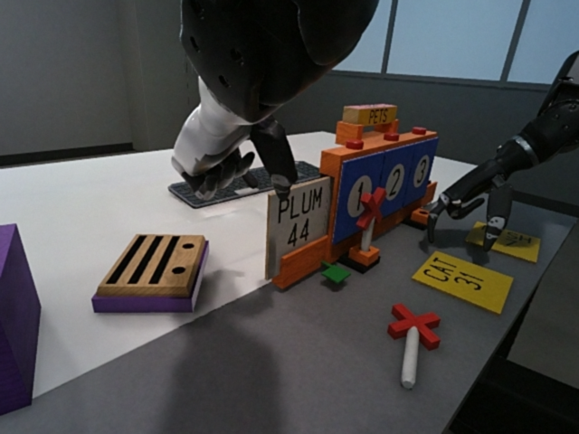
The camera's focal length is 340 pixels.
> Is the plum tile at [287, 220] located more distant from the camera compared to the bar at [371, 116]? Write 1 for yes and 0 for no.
0
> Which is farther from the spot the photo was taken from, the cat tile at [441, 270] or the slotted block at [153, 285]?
the cat tile
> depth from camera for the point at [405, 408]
roughly 0.296 m
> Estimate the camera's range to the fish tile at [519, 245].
roughly 0.594 m
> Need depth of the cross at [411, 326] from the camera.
roughly 0.374 m
